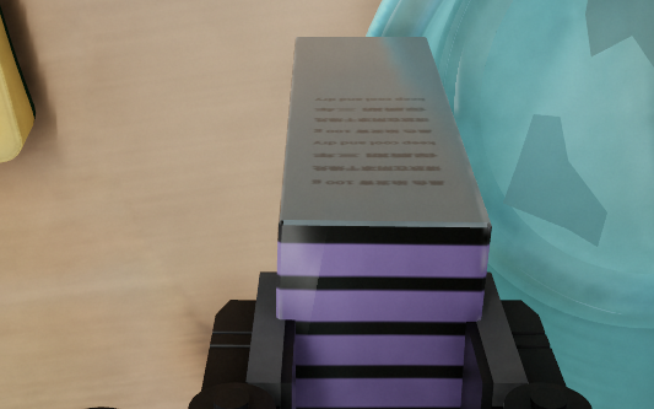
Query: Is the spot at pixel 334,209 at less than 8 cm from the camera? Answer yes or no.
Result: no
